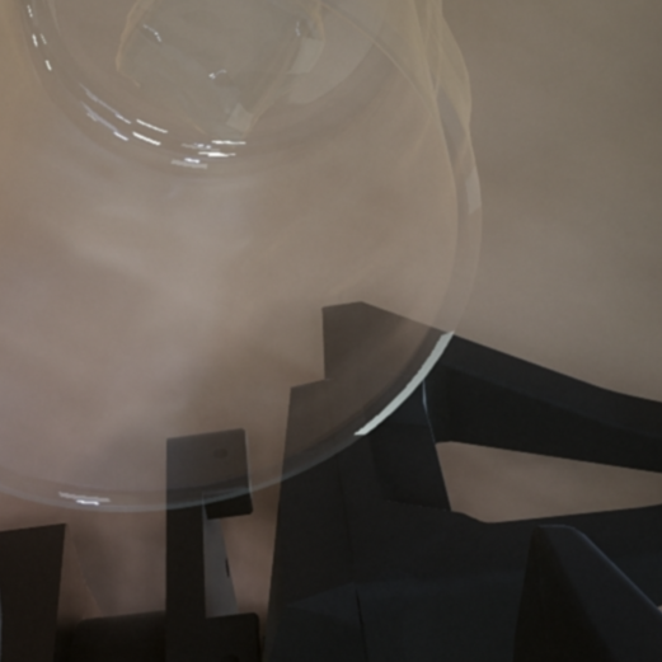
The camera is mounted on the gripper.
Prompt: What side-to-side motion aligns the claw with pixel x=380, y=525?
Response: It's 18 millimetres to the right.

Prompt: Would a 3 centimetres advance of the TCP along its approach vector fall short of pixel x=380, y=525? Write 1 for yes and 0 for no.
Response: 1

